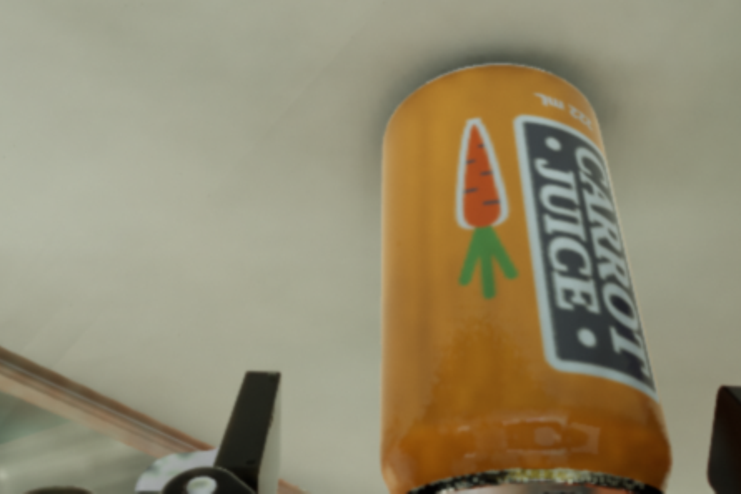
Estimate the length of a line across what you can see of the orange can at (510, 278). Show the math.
Real size ~ 5.2 cm
Edge pixels: (381, 278), (632, 278)
Size in pixels = 632 - 381 = 251 px
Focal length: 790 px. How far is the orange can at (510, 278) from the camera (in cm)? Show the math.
Distance = focal length * real size / size in pixels = 790 * 5.2 / 251 = 16.4 cm
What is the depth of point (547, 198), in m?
0.163
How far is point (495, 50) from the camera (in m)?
0.192
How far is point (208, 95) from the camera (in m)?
0.207
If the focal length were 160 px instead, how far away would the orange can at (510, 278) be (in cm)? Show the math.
Distance = focal length * real size / size in pixels = 160 * 5.2 / 251 = 3.3 cm
